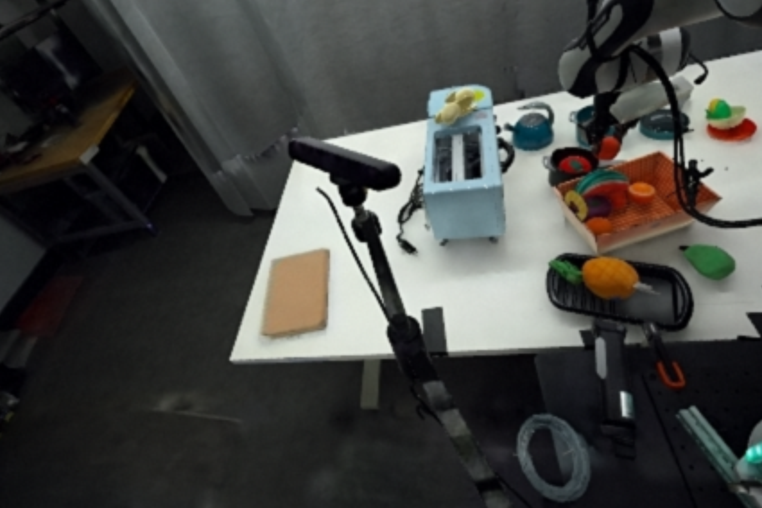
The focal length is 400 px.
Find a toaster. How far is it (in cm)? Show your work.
Position in the image: (467, 200)
Edges: (424, 160), (507, 171)
Size in pixels = √((507 − 424)² + (171 − 160)²) = 84 px
True size ≈ 20.2 cm
Distance = focal length × true size ÷ size in pixels = 400 × 20.2 ÷ 84 = 96.2 cm
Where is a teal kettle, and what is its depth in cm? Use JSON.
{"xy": [520, 133], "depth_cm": 122.0}
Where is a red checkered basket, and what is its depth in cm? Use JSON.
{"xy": [671, 218], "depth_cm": 84.2}
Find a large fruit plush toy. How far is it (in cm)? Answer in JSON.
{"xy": [605, 273], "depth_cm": 79.6}
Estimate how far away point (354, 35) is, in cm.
172.1
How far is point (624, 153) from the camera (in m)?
1.112
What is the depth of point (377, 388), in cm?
154.1
